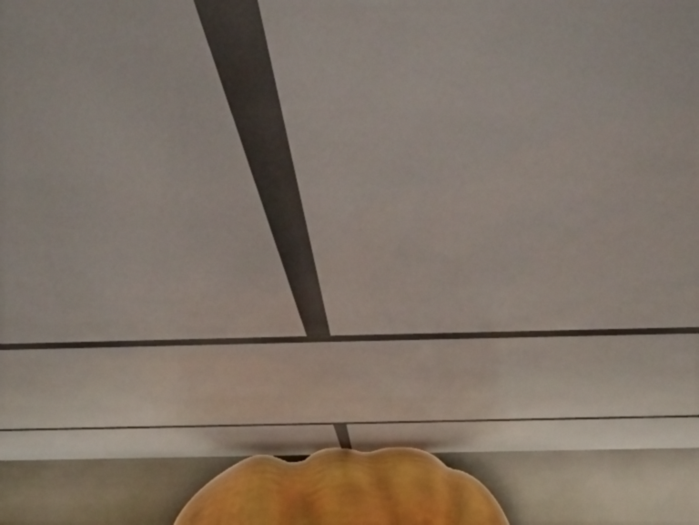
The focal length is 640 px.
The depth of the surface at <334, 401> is 6.9cm.
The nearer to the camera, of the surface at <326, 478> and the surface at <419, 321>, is the surface at <419, 321>.
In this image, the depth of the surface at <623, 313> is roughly 4.3cm.
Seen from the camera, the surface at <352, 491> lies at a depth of 9.4cm.
